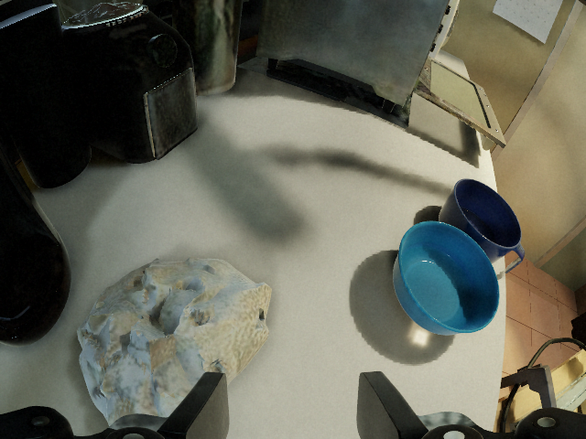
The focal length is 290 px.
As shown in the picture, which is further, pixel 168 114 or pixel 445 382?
pixel 168 114

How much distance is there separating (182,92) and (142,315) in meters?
0.248

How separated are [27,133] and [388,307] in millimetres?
395

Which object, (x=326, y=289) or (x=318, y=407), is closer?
(x=318, y=407)

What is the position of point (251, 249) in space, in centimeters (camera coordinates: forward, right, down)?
(26.5, -3.8, 2.7)

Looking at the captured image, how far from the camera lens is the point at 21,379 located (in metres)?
0.138

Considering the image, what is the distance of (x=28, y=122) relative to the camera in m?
0.191

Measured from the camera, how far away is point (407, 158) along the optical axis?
409 mm

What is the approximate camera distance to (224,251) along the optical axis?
0.848 ft

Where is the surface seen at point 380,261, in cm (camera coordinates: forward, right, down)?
(28.1, 8.7, 4.2)

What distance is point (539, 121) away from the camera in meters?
1.111

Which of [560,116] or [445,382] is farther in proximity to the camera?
[560,116]

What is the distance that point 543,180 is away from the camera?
1292mm

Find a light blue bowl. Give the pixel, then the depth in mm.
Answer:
[468,300], 256 mm

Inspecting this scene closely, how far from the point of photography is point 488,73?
111.3 cm

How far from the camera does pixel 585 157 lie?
104.4 centimetres

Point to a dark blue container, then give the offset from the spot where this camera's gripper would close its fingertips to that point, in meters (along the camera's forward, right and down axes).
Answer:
(474, 198), offset (0.260, 0.244, -0.086)

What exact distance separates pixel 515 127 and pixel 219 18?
1.576m

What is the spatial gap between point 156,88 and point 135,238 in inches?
6.05
